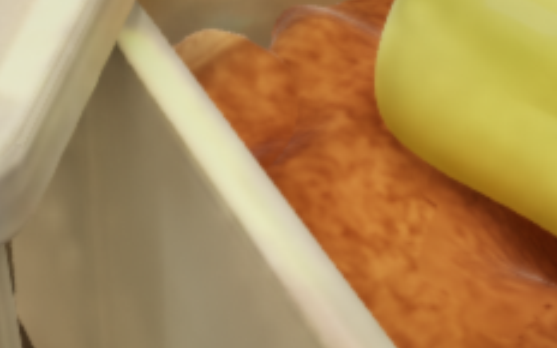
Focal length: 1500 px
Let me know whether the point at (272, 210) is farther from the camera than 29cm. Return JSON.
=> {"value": false}
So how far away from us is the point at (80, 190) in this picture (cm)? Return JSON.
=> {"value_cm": 19.9}
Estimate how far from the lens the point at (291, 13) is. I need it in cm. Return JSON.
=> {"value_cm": 23.0}
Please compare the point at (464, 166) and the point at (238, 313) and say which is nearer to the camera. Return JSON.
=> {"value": "point at (238, 313)"}
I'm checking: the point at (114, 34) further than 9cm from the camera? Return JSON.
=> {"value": true}
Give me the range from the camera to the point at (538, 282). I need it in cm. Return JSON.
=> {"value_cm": 18.3}
